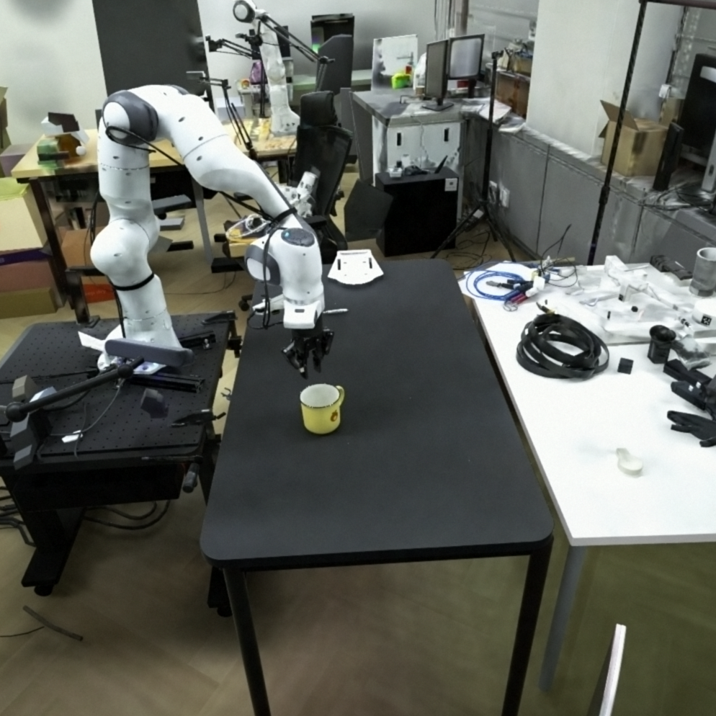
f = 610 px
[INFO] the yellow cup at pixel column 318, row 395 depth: 1.48 meters.
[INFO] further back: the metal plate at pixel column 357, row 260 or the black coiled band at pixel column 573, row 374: The metal plate.
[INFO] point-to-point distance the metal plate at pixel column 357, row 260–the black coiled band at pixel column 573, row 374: 0.92 meters.
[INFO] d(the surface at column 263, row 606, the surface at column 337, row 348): 0.84 meters.
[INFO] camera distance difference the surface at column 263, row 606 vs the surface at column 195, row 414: 0.43 meters.
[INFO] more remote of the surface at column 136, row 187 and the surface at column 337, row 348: The surface at column 337, row 348.
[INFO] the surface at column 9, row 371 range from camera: 1.71 meters.
